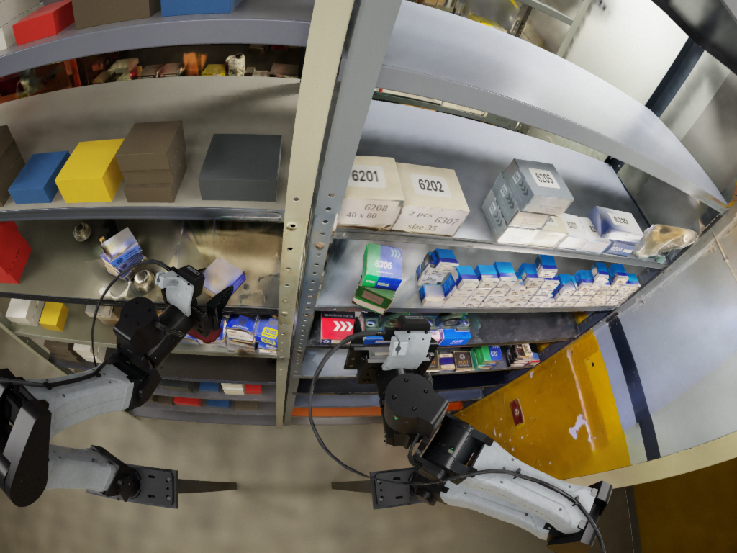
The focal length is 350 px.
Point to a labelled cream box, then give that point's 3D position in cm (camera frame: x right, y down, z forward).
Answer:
(432, 189), at (9.6, -13.0, 50.9)

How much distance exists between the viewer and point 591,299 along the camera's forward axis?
0.83m

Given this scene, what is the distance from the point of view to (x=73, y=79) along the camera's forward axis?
0.91 m

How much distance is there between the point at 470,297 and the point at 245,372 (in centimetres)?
78.2

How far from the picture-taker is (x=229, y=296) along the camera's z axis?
617mm

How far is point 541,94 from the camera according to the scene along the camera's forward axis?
0.38 meters

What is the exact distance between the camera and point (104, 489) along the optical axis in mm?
370

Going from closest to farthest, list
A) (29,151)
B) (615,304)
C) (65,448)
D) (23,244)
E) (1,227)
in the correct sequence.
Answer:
(65,448) → (29,151) → (1,227) → (23,244) → (615,304)

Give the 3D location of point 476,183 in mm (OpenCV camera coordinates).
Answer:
(214, -184, 662)

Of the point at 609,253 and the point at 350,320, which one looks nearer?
the point at 609,253

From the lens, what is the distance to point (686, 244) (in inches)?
24.54

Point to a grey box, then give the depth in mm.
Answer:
(504, 202), 537 mm

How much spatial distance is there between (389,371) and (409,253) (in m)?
0.39

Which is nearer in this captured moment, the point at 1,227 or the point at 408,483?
the point at 408,483

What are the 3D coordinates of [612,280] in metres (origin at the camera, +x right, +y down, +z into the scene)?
(0.659, 0.011, 0.793)

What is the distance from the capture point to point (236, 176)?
1.416 feet

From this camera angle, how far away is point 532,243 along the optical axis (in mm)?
579

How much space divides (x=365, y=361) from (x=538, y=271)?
46.6 cm

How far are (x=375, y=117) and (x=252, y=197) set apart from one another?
0.39m

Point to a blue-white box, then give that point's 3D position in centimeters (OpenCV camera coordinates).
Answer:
(604, 219), at (46.9, -11.2, 58.5)
